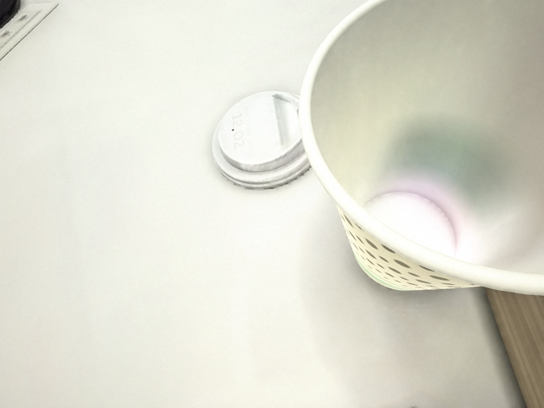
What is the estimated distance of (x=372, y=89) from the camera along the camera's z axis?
97 millimetres

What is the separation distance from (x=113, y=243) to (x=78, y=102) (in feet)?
0.618

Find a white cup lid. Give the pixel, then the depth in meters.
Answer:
[265,139], 0.190 meters

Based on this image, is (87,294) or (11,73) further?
(11,73)

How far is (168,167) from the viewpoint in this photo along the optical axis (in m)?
0.226

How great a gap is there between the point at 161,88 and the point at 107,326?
21.9cm

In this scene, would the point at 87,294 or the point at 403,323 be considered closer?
the point at 403,323

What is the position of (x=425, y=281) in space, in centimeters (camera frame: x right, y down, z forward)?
(4.4, 2.2, 7.2)

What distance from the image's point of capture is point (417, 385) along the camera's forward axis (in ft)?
0.403

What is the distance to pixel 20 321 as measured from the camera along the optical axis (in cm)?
19.6

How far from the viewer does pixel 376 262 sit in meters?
0.085

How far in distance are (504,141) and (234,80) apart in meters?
0.223

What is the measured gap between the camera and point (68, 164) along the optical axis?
0.257 metres

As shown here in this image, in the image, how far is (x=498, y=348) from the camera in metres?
0.120

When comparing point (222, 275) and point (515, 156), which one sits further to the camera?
point (222, 275)

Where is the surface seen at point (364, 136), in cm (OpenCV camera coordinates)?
(4.1, -3.0, 11.4)

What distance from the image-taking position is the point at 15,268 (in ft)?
0.715

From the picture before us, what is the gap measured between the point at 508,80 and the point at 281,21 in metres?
0.254
